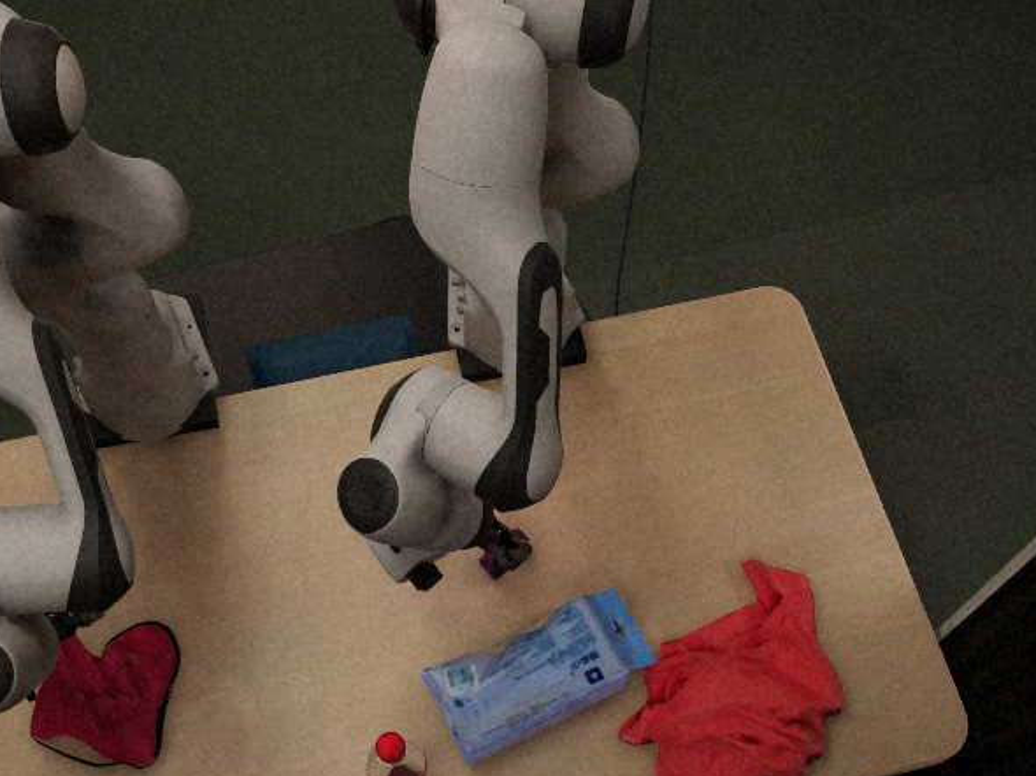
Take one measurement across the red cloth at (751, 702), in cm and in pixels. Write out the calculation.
Real span ≈ 21.1 cm
Edge pixels: (684, 635), (810, 761)
Span in pixels = √((810 − 684)² + (761 − 635)²) = 178 px
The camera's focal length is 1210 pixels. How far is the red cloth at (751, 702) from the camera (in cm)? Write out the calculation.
Distance = focal length × real span ÷ span in pixels = 1210 × 21.1 ÷ 178 = 143.4 cm
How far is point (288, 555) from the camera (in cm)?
154.0
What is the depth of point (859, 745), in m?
1.454
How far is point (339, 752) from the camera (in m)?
1.444
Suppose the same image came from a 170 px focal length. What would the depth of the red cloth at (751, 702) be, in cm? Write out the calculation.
Distance = focal length × real span ÷ span in pixels = 170 × 21.1 ÷ 178 = 20.2 cm
